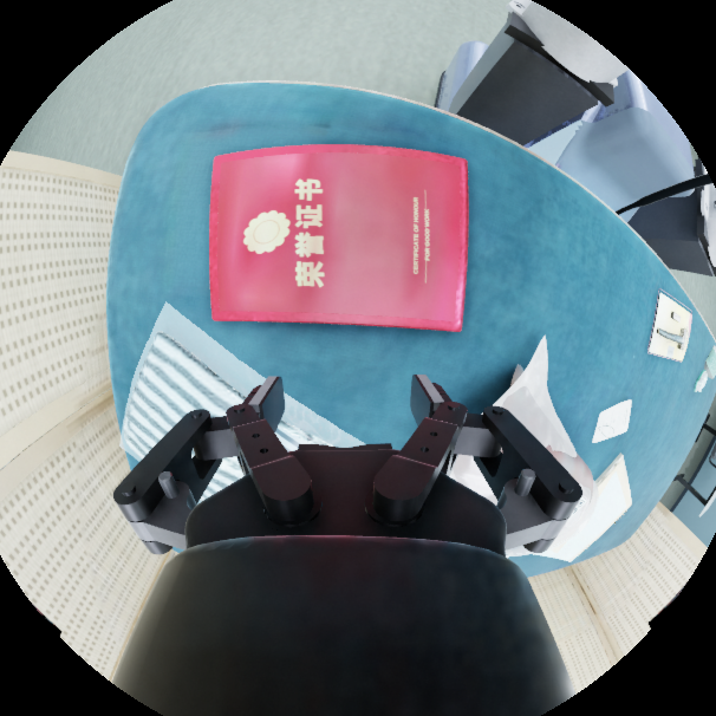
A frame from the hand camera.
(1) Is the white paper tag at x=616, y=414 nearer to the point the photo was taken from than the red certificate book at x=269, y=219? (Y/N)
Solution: N
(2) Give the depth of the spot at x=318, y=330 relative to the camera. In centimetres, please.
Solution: about 23.9 cm
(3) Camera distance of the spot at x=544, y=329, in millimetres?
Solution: about 244 mm
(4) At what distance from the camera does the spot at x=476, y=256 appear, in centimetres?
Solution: about 22.2 cm
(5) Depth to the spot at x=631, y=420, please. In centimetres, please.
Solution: about 29.5 cm
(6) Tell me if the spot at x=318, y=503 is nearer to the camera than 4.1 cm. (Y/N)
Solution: N
